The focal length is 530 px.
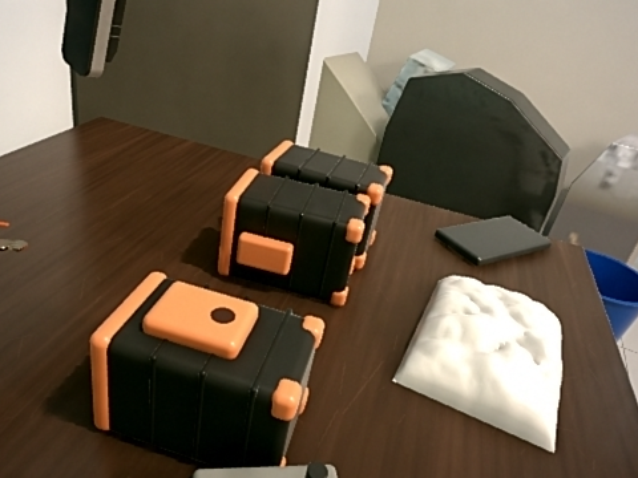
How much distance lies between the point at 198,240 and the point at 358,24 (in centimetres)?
164.7

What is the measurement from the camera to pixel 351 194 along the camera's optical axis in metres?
0.51

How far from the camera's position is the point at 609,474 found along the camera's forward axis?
38.8cm

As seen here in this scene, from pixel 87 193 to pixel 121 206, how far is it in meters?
0.05

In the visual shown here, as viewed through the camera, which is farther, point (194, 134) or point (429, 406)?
point (194, 134)

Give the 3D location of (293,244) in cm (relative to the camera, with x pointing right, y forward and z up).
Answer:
(-2.4, 47.5, -0.5)

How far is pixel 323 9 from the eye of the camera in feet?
5.24

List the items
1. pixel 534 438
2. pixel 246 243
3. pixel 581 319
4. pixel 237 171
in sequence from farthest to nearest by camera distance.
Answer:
pixel 237 171 → pixel 581 319 → pixel 246 243 → pixel 534 438

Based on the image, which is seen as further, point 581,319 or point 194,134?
point 194,134

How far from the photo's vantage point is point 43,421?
1.090ft

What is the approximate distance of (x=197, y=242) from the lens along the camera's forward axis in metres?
0.55

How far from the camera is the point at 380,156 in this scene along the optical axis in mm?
1755

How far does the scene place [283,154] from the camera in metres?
0.56

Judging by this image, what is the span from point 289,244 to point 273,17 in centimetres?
97.2

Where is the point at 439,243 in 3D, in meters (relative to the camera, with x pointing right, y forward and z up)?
(0.145, 0.649, -0.006)

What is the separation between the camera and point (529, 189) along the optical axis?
1631 millimetres

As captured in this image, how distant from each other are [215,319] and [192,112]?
84.3 centimetres
